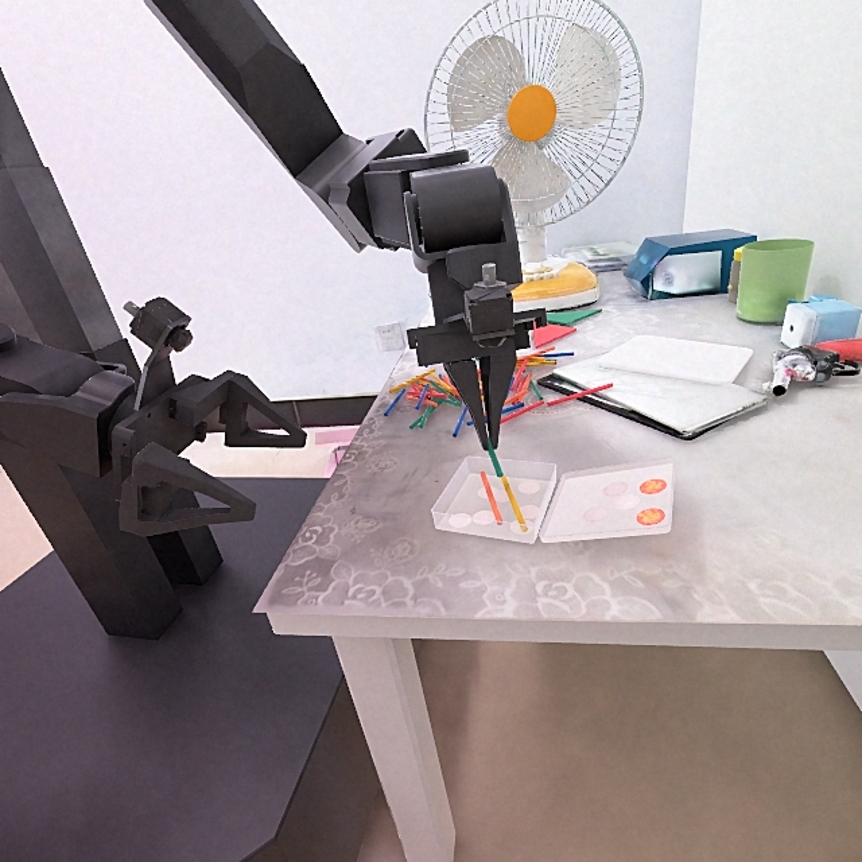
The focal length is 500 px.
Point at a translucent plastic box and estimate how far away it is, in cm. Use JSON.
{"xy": [578, 516], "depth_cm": 36.7}
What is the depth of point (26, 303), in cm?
54.1
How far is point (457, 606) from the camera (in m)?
0.325
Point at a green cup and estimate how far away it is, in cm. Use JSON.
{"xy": [758, 292], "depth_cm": 67.8}
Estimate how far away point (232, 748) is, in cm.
48.9
